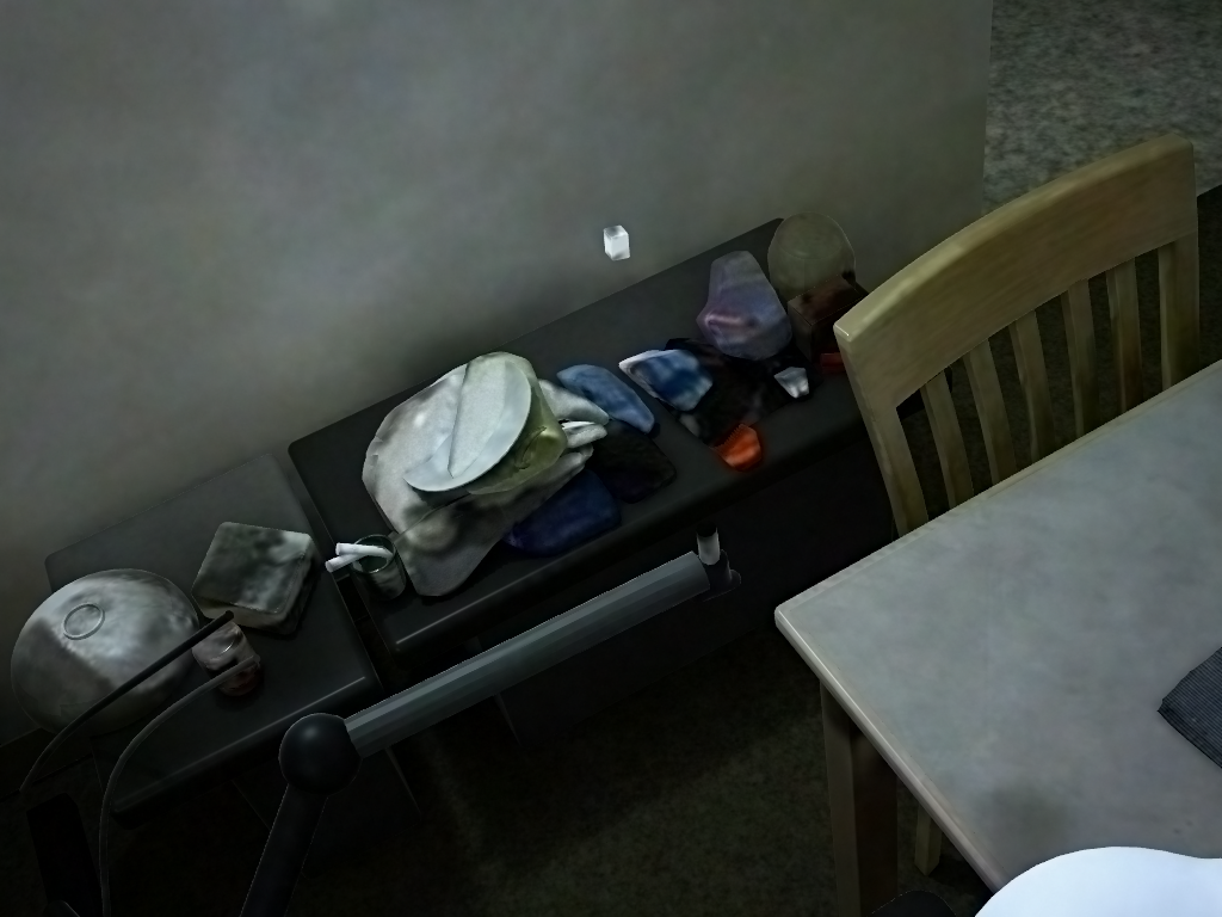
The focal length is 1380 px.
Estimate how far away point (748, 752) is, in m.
1.970
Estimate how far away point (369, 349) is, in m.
1.905
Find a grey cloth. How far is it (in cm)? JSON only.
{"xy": [431, 565], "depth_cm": 164.1}
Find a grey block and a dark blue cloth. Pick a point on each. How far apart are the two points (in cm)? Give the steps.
Grey block: pixel (242, 573), depth ≈ 168.1 cm
Dark blue cloth: pixel (592, 500), depth ≈ 168.9 cm
Offset in the image plane ≈ 43.4 cm
Depth offset = 168.9 - 168.1 = 0.8 cm
Straight-line distance = sqrt(offset in the image plane^2 + depth offset^2) = sqrt(43.4^2 + 0.8^2) = 43.4 cm
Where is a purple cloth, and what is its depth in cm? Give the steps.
Pixel: (740, 309)
Edge pixels: (700, 330), (775, 292)
Apparent size = sqrt((775 - 700)^2 + (330 - 292)^2) = 84 px
True size ≈ 11.3 cm
Depth = focal length * true size / apparent size = 1380 * 11.3 / 84 = 185.6 cm
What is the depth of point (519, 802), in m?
1.974
